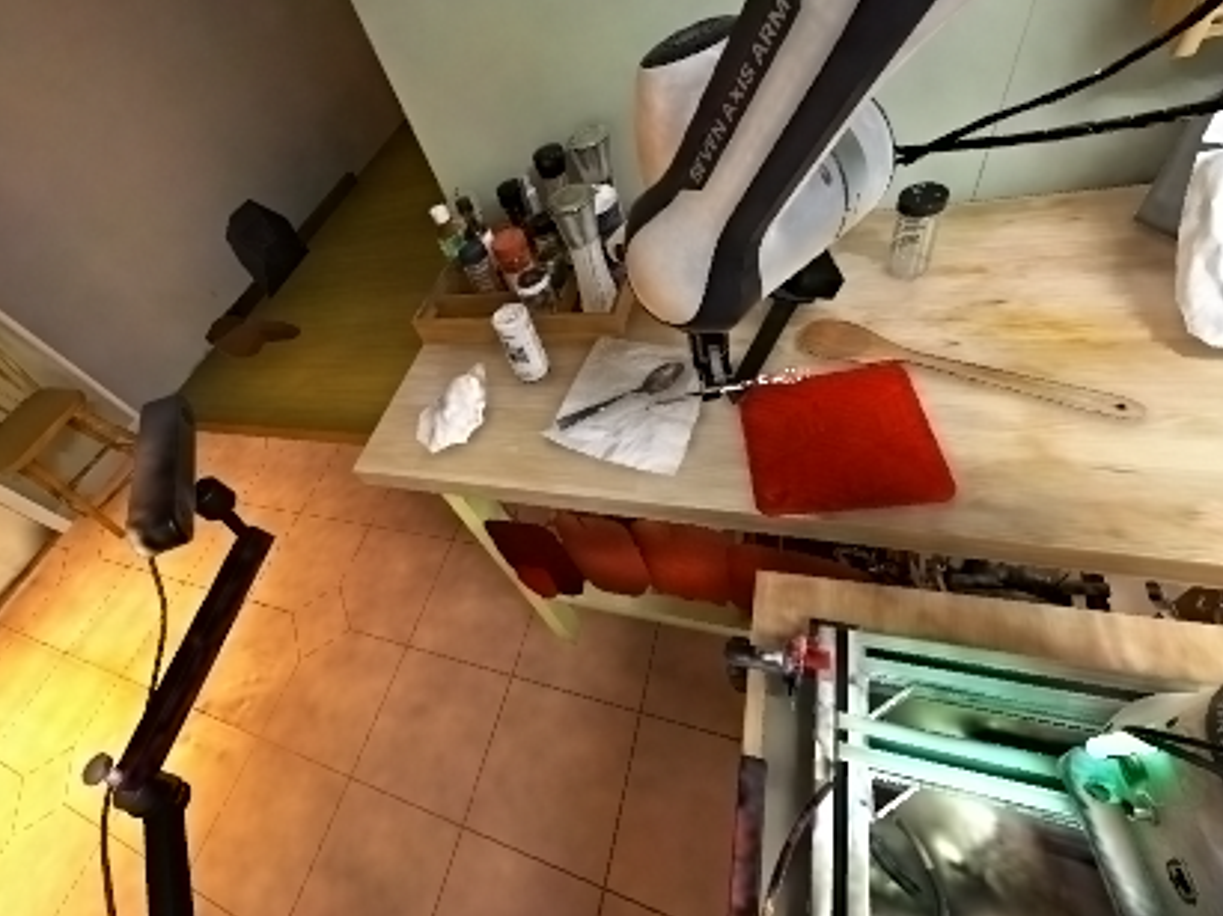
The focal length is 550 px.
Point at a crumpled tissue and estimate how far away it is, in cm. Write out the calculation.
Position in the image: (435, 426)
Edges: (427, 445), (484, 382)
Span in pixels = √((484 - 427)² + (445 - 382)²) = 85 px
Physical span ≈ 12.5 cm
Depth = focal length × physical span / span in pixels = 550 × 12.5 / 85 = 80.9 cm
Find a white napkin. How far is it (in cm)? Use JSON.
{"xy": [656, 438], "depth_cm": 69.3}
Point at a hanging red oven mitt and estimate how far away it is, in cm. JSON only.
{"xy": [519, 548], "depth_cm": 92.3}
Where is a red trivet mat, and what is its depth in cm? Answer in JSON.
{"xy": [891, 462], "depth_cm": 57.9}
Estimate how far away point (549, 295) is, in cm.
83.4
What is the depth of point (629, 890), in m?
1.16
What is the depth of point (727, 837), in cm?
116.4
